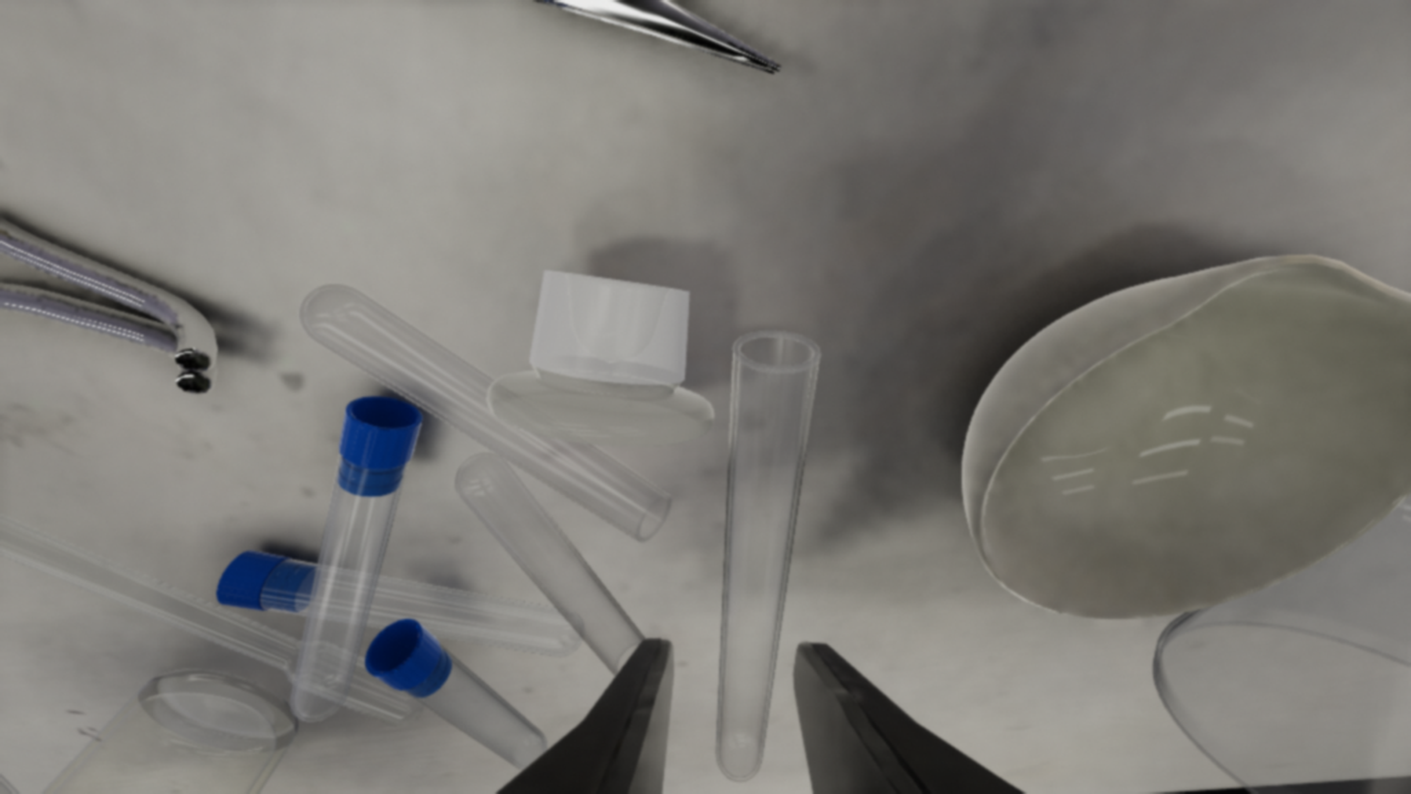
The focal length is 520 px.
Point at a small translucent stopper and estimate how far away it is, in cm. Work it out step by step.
Location: (615, 392)
Edge pixels: (595, 443), (618, 280)
Apparent span = √((618 − 595)² + (443 − 280)²) = 165 px
True span ≈ 2.2 cm
Depth = focal length × true span / apparent span = 520 × 2.2 / 165 = 6.9 cm
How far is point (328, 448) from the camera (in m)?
0.115
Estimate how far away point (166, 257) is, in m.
0.092
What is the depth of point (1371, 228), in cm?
8.5
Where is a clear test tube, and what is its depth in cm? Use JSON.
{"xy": [594, 469], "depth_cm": 10.3}
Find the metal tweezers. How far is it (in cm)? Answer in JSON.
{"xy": [657, 22], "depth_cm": 6.4}
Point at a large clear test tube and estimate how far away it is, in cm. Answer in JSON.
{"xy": [775, 407], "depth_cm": 8.8}
